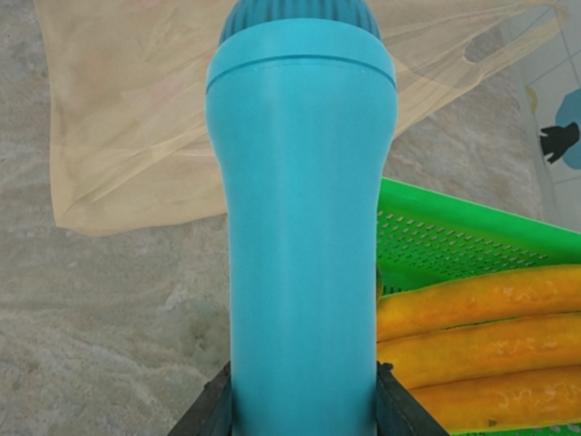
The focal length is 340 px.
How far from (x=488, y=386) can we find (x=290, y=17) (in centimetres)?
25.9

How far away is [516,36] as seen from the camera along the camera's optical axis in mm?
438

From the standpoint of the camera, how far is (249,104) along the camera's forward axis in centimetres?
6.5

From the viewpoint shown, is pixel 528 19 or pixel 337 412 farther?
pixel 528 19

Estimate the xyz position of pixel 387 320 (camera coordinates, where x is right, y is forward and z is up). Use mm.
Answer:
(70, 244, -74)

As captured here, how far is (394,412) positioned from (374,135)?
0.180 feet

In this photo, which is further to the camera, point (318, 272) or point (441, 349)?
point (441, 349)

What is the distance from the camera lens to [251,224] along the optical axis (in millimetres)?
70

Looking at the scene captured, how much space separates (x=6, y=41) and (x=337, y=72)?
0.338 metres

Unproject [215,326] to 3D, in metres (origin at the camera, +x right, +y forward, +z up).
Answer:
(-0.056, 0.253, -0.082)

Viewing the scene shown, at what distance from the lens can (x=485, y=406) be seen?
22.2cm

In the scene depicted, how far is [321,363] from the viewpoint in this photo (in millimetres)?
67

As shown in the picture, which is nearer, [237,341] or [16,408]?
[237,341]

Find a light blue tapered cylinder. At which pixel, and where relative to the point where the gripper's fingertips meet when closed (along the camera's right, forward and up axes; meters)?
[290,161], offset (-0.003, -0.027, 0.056)

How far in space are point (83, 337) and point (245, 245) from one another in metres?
0.222

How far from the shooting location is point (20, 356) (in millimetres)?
221

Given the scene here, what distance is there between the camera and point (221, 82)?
6.9 centimetres

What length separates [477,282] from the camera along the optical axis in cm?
24.0
